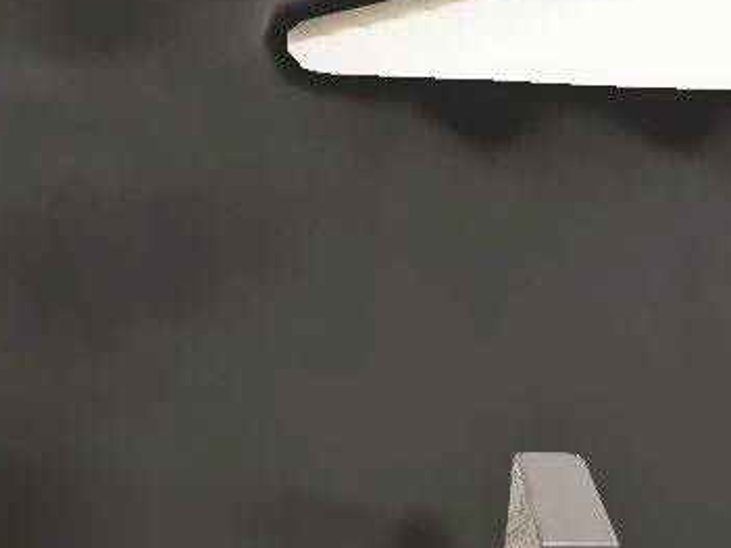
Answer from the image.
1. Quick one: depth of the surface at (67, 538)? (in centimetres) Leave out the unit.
19.5
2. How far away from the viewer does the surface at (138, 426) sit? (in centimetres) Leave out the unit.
19.9
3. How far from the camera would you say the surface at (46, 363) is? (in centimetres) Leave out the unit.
20.0
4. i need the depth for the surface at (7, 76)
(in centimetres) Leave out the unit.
21.0
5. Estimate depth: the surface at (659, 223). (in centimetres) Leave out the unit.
21.2
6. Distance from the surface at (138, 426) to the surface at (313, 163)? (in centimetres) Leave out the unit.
4.6
